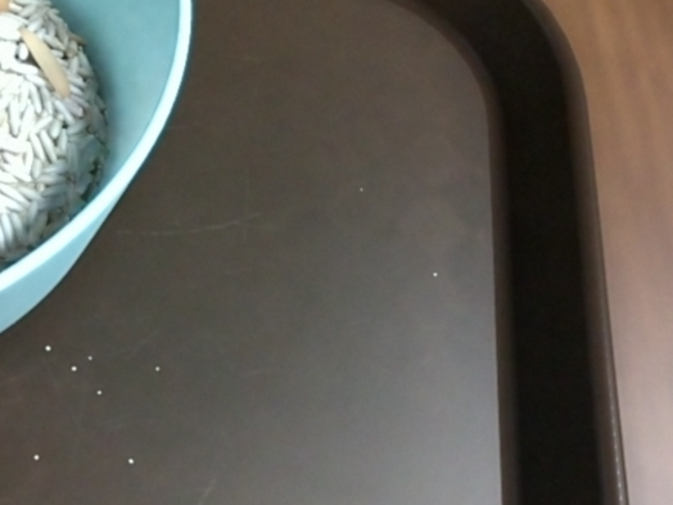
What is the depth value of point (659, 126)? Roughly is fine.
21 cm
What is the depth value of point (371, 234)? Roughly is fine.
17 cm
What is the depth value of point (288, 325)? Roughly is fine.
15 cm
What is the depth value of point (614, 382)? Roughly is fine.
15 cm
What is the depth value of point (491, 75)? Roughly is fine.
20 cm
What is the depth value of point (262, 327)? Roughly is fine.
15 cm
